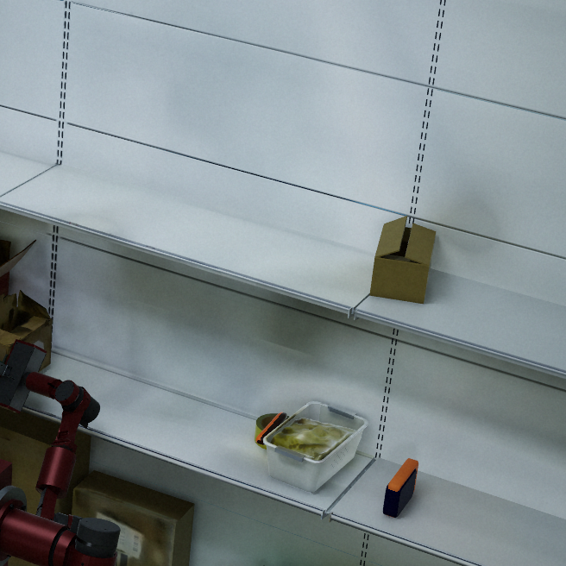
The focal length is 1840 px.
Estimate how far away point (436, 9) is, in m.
3.85
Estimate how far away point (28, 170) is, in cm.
442.0
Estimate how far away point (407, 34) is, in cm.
390.1
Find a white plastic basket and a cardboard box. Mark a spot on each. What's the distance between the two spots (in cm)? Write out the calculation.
White plastic basket: at (296, 470), depth ≈ 412.6 cm
Cardboard box: at (403, 261), depth ≈ 386.7 cm
Gap across the image ≈ 51.0 cm
Depth gap = 412.6 - 386.7 = 25.9 cm
Total distance = √(gap across the image² + depth gap²) = √(51.0² + 25.9²) = 57.2 cm
